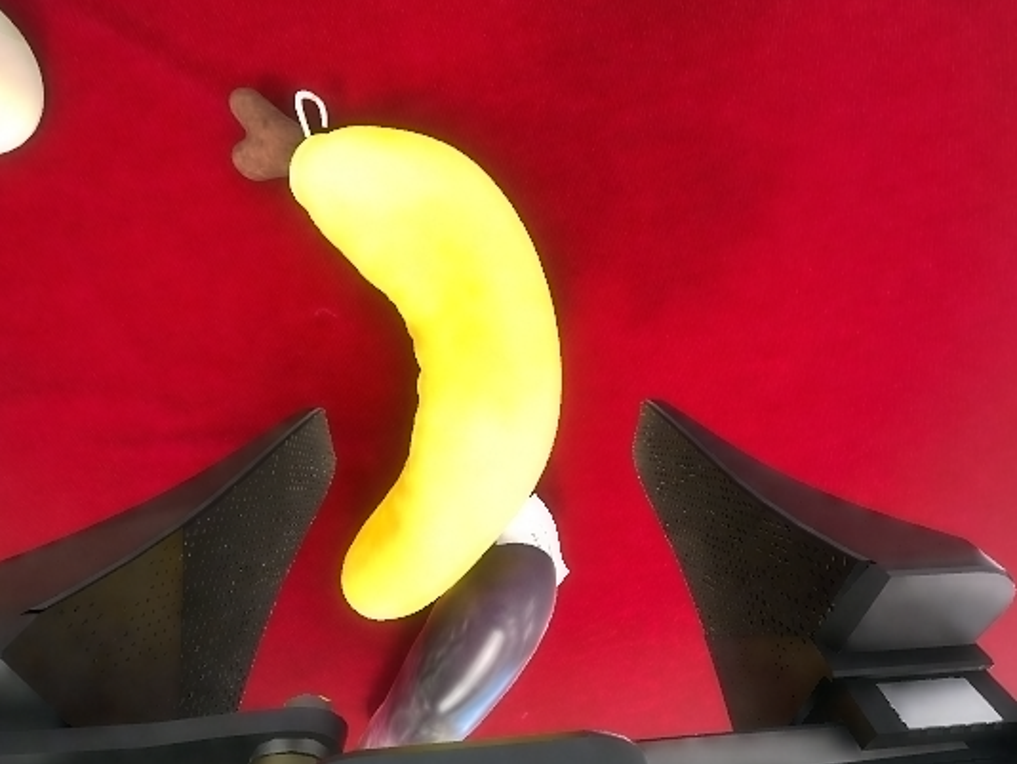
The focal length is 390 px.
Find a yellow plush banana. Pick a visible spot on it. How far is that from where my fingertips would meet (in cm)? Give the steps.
Where the fingertips would meet: pixel (487, 429), depth: about 11.7 cm
Yellow plush banana: pixel (501, 313), depth: about 10.8 cm
Forward = object depth - fingertip depth = 10.8 - 11.7 = -0.9 cm
Right of the fingertips: about 0.4 cm
Down from the fingertips: about -3.3 cm
Straight-line distance = sqrt(forward^2 + right^2 + down^2) = sqrt((-0.9)^2 + 0.4^2 + (-3.3)^2) = 3.4 cm
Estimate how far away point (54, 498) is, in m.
0.163
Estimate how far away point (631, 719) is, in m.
0.221
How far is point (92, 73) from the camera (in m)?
0.128
